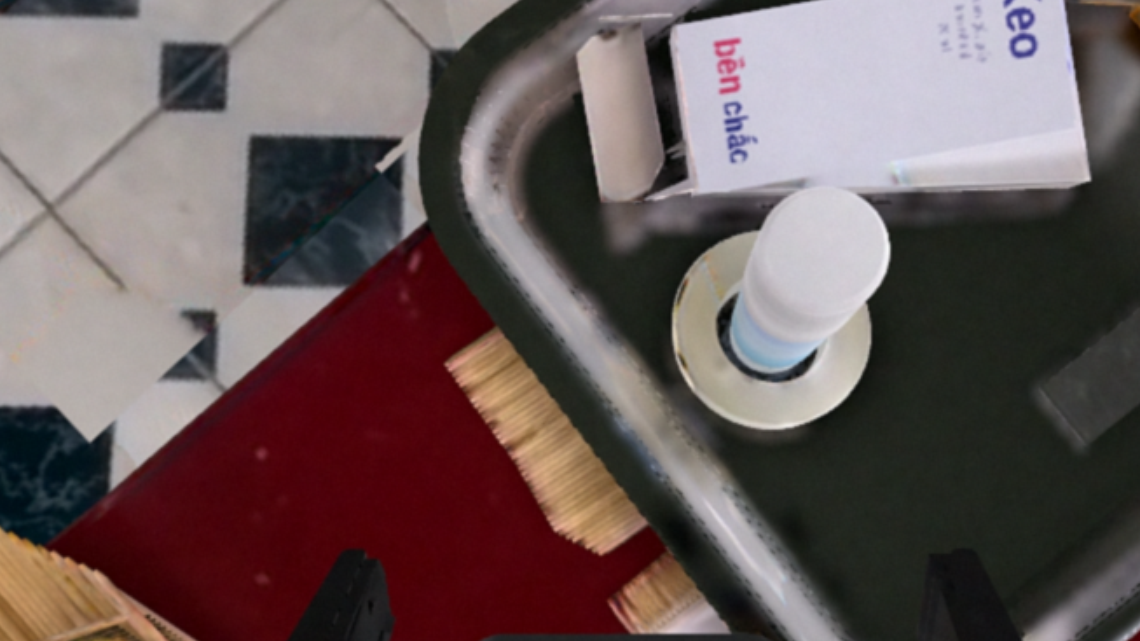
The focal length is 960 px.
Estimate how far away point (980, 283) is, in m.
0.251
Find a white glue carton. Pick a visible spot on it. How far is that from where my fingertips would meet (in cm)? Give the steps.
Where the fingertips would meet: at (659, 592), depth ≈ 14.8 cm
White glue carton: at (933, 89), depth ≈ 23.7 cm
Ahead = object depth - fingertip depth = 23.7 - 14.8 = 8.9 cm
Right of the fingertips ≈ 6.5 cm
Down from the fingertips ≈ -10.7 cm
Distance = √(ahead² + right² + down²) = √(8.9² + 6.5² + (-10.7)²) = 15.4 cm
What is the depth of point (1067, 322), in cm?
25.0
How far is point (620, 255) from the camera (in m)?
0.250
